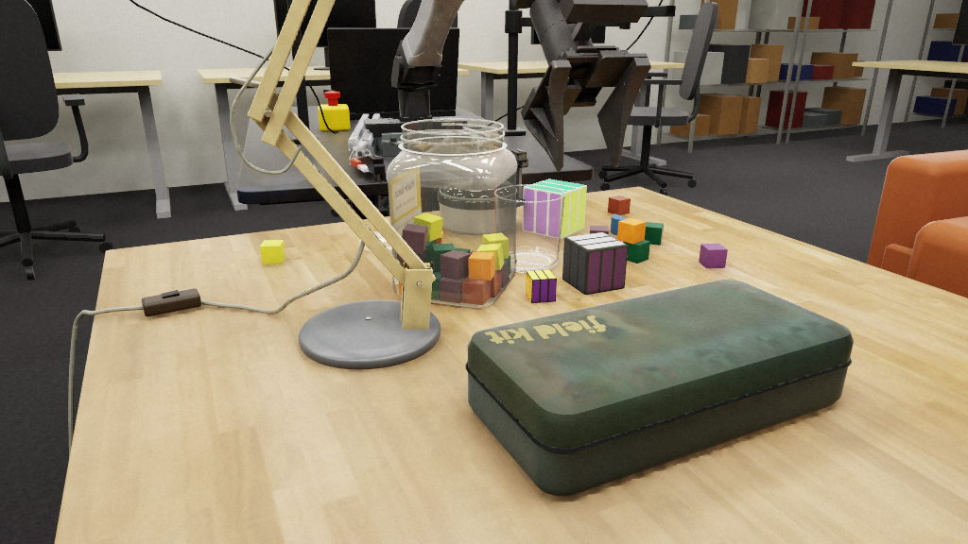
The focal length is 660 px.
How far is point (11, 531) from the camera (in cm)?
138.8
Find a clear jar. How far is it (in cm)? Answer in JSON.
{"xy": [474, 226], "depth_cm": 69.1}
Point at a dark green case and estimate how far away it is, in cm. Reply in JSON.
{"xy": [599, 425], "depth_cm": 42.5}
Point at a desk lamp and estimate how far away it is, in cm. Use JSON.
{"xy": [393, 341], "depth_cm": 62.4}
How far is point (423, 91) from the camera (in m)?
1.27
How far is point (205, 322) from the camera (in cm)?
69.7
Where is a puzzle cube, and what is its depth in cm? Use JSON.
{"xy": [590, 263], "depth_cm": 75.3}
